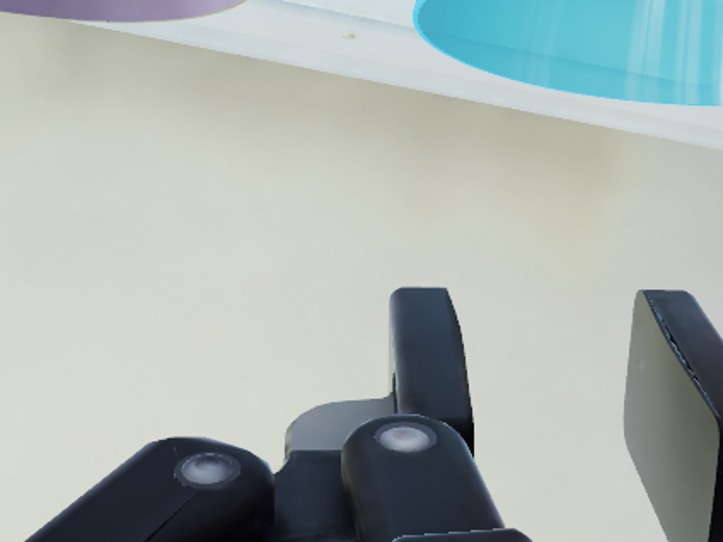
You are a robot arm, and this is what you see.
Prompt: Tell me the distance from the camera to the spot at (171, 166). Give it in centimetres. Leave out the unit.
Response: 64.1

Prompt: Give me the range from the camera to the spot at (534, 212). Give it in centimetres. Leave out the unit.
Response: 68.3

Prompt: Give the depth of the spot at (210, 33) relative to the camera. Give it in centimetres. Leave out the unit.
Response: 56.7

